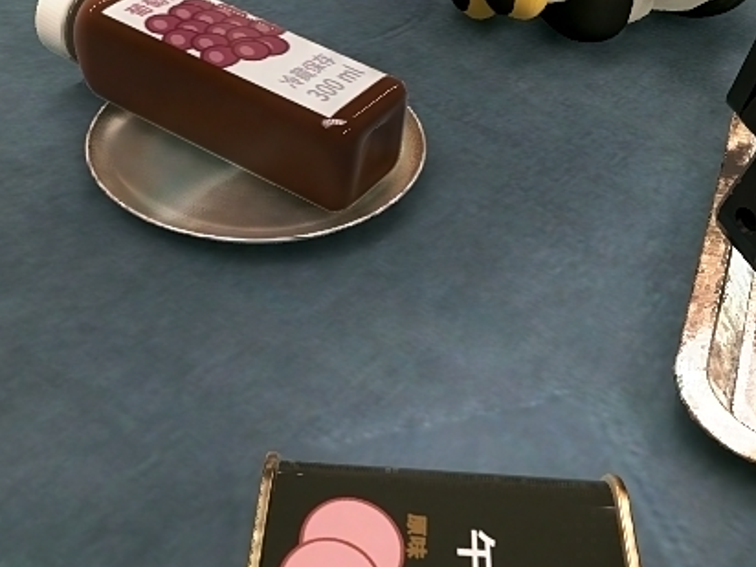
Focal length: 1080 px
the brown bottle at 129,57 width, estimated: 59 millimeters
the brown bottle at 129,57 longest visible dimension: 150 millimeters
